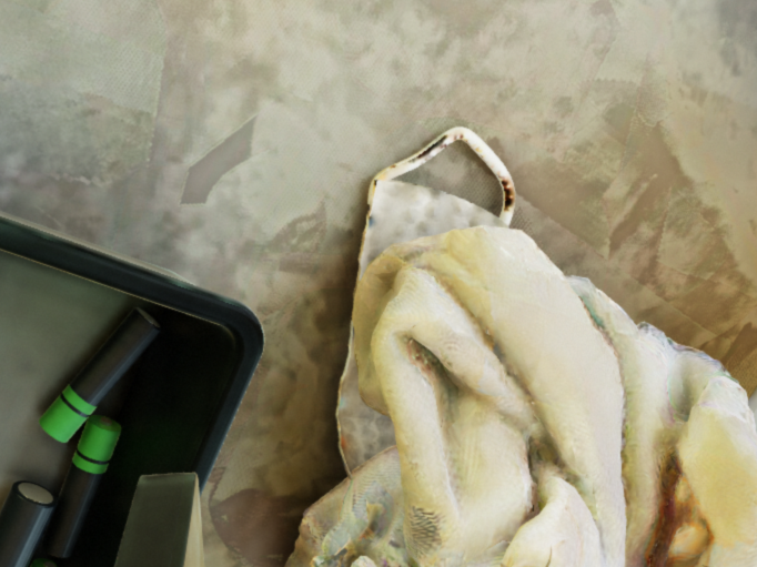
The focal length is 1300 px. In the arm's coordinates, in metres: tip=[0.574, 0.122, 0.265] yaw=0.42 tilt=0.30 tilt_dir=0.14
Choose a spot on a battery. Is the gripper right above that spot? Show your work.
Battery: pixel (62, 517)
Where the gripper would land: (177, 112)
Offset right in the picture ≈ -0.046 m
Offset up in the picture ≈ -0.112 m
Picture right, in the arm's axes = (cos(yaw), sin(yaw)) = (cos(0.42), sin(0.42)) = (0.913, 0.408)
Picture up, in the arm's axes = (-sin(yaw), cos(yaw)) = (-0.408, 0.913)
Move = offset right · picture right + offset up · picture up = -0.046 · (0.913, 0.408) + (-0.112) · (-0.408, 0.913) = (0.004, -0.121) m
Goal = tip + move = (0.574, 0.122) + (0.004, -0.121) = (0.578, 0.001) m
Length of the move = √(0.004² + (-0.121)²) = 0.121 m
Lined up (within 0.02 m)? 0.121 ≥ 0.02, so no
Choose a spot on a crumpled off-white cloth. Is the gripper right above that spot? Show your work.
Crumpled off-white cloth: pixel (586, 433)
Where the gripper would land: (177, 112)
Offset right in the picture ≈ 0.094 m
Offset up in the picture ≈ -0.083 m
Picture right, in the arm's axes = (cos(yaw), sin(yaw)) = (cos(0.42), sin(0.42)) = (0.913, 0.408)
Picture up, in the arm's axes = (-sin(yaw), cos(yaw)) = (-0.408, 0.913)
Move = offset right · picture right + offset up · picture up = 0.094 · (0.913, 0.408) + (-0.083) · (-0.408, 0.913) = (0.120, -0.037) m
Goal = tip + move = (0.574, 0.122) + (0.120, -0.037) = (0.694, 0.085) m
Length of the move = √(0.120² + (-0.037)²) = 0.126 m
Lined up (within 0.02 m)? 0.126 ≥ 0.02, so no
